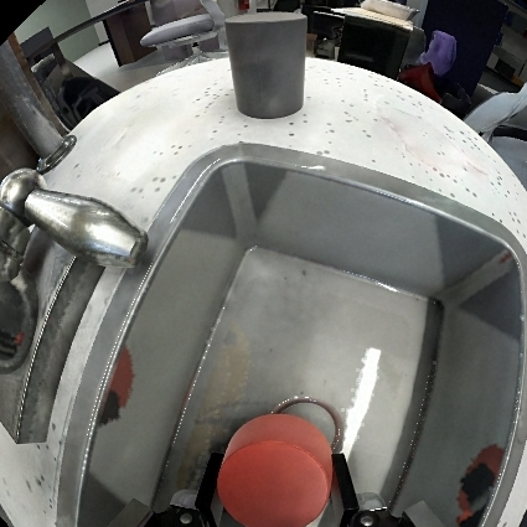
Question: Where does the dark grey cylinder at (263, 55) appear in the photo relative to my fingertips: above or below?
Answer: above

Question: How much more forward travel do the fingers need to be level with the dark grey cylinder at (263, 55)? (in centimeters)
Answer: around 1.0 cm

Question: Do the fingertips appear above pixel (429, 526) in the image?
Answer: yes

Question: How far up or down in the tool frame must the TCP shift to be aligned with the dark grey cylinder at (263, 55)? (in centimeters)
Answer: up: 20.3 cm

